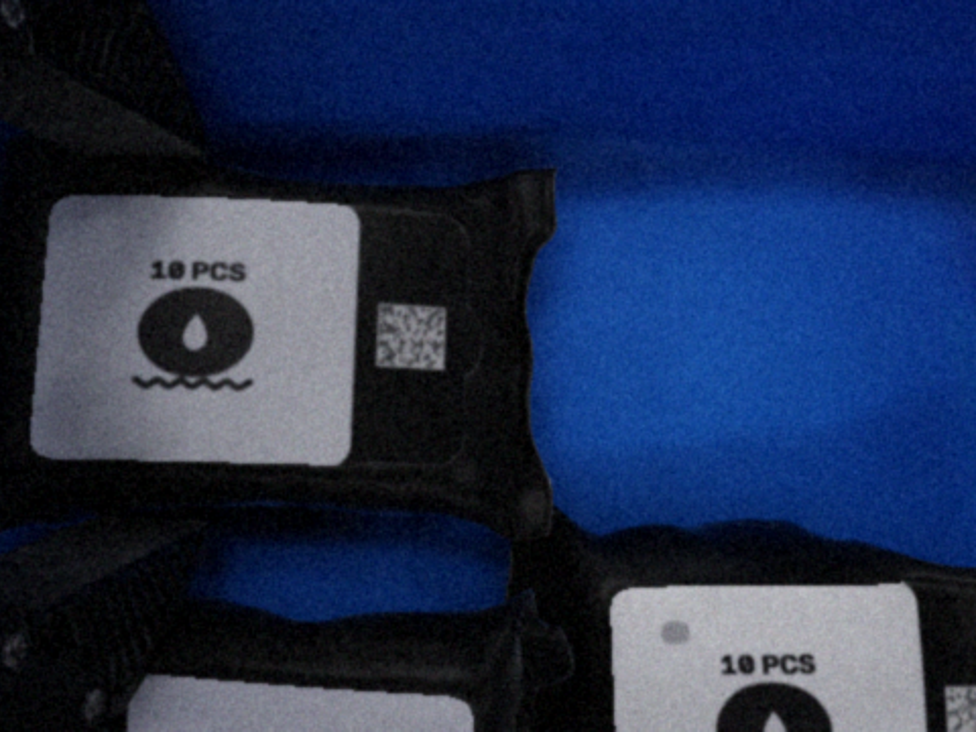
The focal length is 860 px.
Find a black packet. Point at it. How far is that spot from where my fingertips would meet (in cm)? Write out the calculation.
Where the fingertips would meet: at (181, 340), depth ≈ 19.5 cm
Black packet: at (74, 401), depth ≈ 17.2 cm
Forward = object depth - fingertip depth = 17.2 - 19.5 = -2.3 cm
Right of the fingertips ≈ -1.3 cm
Down from the fingertips ≈ 1.3 cm
Distance = √(forward² + right² + down²) = √((-2.3)² + (-1.3)² + 1.3²) = 2.9 cm
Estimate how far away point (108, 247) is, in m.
0.176
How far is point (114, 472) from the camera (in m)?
0.171
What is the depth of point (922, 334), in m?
0.228
